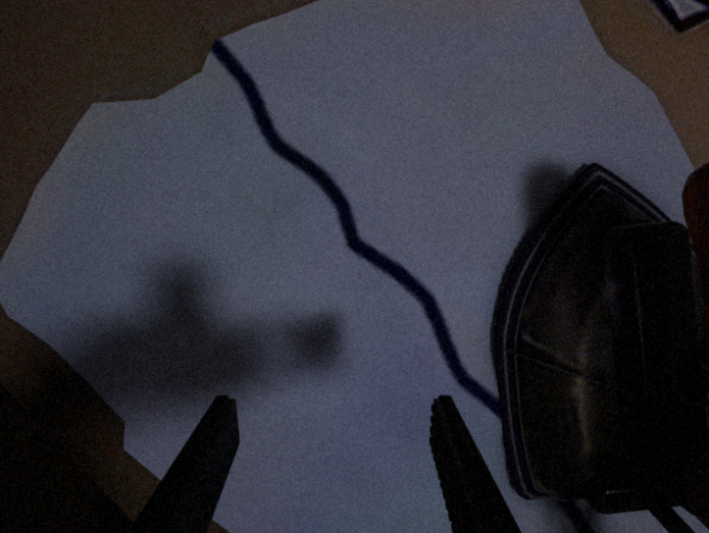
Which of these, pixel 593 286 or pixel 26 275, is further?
pixel 26 275

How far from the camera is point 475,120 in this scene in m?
0.270

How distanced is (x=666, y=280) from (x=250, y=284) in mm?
236

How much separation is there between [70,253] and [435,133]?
0.252 metres

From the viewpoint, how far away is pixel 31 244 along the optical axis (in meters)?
0.270

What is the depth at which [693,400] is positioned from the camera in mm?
218

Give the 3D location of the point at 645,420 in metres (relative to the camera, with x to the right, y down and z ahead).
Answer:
(0.153, 0.081, 0.219)

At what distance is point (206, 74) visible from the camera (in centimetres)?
26.5

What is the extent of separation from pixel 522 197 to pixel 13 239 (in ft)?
1.090

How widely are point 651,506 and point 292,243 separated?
0.822 feet

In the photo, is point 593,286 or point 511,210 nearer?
point 593,286

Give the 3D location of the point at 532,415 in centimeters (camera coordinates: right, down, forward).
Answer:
(10.8, 9.1, 25.2)

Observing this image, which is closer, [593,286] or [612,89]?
[593,286]

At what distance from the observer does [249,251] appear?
26.8cm

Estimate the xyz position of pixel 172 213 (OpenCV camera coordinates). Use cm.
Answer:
(-11.9, -3.4, 27.0)

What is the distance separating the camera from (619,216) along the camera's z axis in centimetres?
24.0

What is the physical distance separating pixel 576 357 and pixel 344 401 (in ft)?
0.470

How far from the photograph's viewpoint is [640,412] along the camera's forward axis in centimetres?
22.0

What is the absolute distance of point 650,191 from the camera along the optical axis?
0.271 meters

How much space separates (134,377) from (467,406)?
221 millimetres

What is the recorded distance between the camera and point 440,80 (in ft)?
0.883
